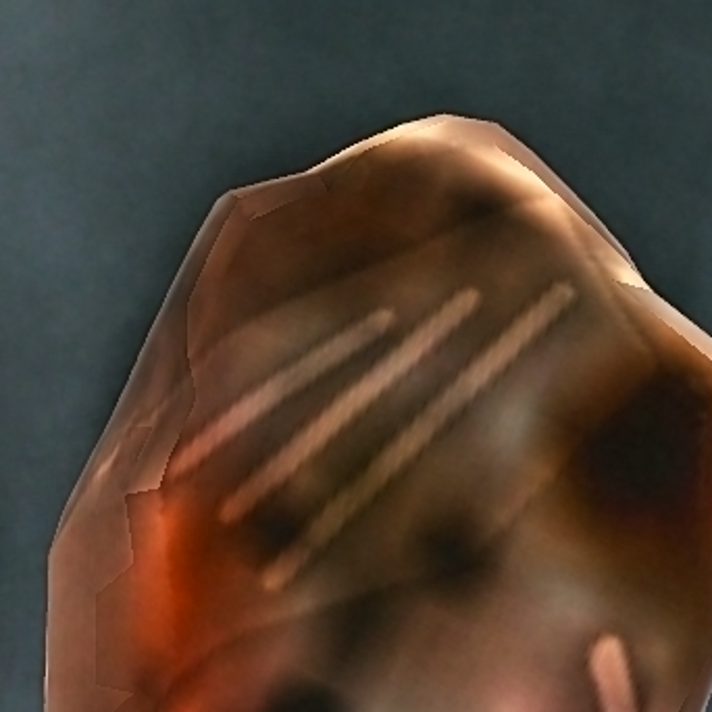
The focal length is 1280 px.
> What's the camera's distance to the spot at [332, 461] (centimetres)?
Looks like 10.7 cm.
> What's the camera's distance to the spot at [454, 598] (centimetres)?
Looks like 10.4 cm.
> What's the camera's distance to the spot at [271, 323] (centimetres)?
Looks like 11.0 cm.
